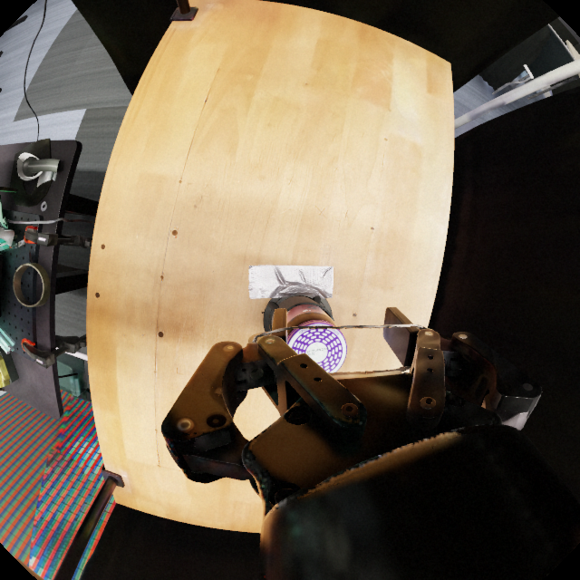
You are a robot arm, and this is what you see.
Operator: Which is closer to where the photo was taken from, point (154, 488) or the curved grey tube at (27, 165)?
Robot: Of point (154, 488) and the curved grey tube at (27, 165), the lower depth value goes to the curved grey tube at (27, 165).
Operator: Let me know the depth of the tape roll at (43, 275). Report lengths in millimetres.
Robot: Looking through the camera, the tape roll at (43, 275) is about 334 mm away.
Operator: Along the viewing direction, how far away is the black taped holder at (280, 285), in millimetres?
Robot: From the lens, the black taped holder at (280, 285) is about 389 mm away.
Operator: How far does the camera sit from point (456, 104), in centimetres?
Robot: The camera sees point (456, 104) at a depth of 121.4 cm.
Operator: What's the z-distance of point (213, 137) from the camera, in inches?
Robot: Point (213, 137) appears at a camera distance of 13.7 in.
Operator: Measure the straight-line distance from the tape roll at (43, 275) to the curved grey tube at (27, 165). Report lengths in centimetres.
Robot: Between the tape roll at (43, 275) and the curved grey tube at (27, 165), the distance is 21.8 cm.
